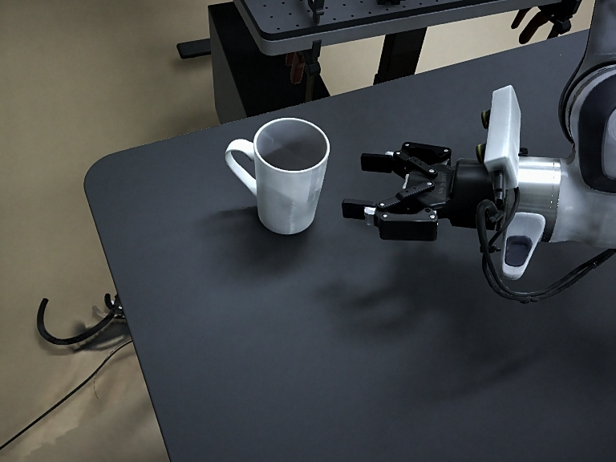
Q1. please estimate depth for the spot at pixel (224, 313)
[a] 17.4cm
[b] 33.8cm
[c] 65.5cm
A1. [c] 65.5cm

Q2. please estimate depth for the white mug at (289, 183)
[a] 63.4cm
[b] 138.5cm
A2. [a] 63.4cm

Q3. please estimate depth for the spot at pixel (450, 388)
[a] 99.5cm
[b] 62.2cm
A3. [b] 62.2cm

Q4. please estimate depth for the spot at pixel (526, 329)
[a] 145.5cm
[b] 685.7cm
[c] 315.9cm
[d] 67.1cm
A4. [d] 67.1cm

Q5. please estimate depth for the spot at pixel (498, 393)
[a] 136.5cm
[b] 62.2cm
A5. [b] 62.2cm

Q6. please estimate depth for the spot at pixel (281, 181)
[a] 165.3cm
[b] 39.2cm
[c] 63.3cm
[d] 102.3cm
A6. [c] 63.3cm

